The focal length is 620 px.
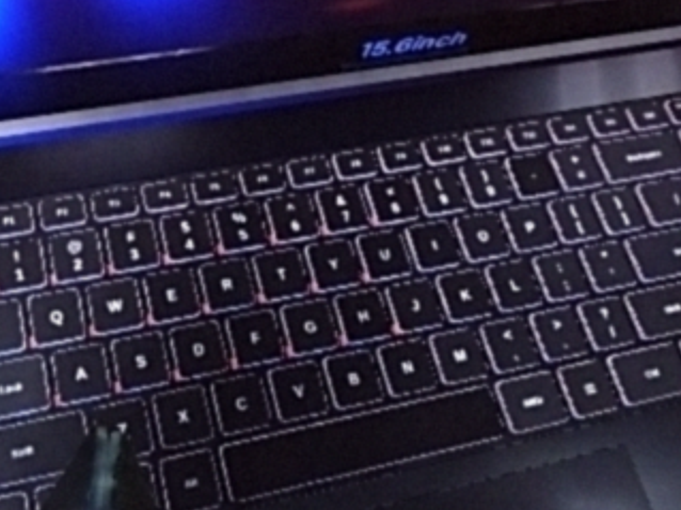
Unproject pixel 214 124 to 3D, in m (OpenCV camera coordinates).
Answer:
(-0.045, -0.045, 0.207)

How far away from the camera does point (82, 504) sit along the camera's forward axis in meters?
0.078

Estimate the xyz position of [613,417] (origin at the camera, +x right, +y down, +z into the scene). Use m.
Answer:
(0.079, 0.051, 0.229)

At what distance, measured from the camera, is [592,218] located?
0.248 metres

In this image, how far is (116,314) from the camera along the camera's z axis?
177mm

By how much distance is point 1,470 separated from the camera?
153mm

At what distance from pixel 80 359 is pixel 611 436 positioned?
16.6cm

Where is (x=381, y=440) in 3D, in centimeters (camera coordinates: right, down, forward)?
(0.8, 5.5, 19.7)

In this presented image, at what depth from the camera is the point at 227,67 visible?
192 millimetres

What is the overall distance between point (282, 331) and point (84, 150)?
8.8cm

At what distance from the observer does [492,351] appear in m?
0.219

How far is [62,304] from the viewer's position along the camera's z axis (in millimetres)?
171

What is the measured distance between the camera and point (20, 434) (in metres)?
0.158

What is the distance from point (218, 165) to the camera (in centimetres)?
20.4
